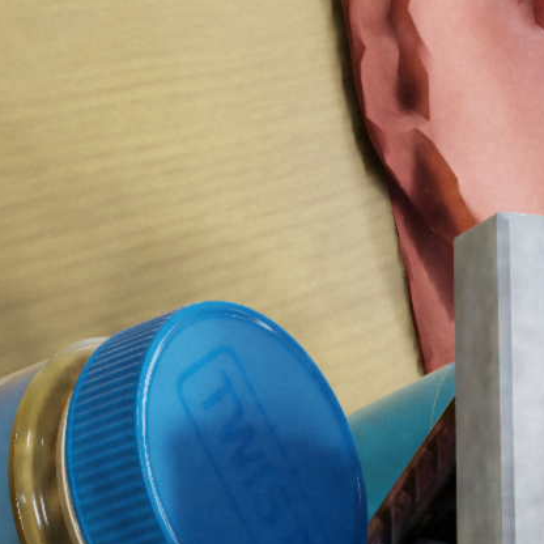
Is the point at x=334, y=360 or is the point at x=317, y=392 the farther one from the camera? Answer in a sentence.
It's the point at x=334, y=360.
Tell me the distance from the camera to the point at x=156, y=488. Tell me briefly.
Approximately 18.7 inches.
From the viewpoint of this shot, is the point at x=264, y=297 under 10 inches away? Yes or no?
No.
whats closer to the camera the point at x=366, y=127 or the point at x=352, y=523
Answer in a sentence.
The point at x=352, y=523 is in front.
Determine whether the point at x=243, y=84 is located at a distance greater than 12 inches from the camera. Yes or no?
Yes.
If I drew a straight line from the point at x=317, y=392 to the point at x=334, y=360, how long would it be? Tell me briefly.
9.3 inches
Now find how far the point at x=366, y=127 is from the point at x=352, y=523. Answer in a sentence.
My estimate is 12.0 inches.
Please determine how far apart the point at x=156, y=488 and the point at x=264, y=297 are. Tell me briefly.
Around 10.8 inches, point to point.
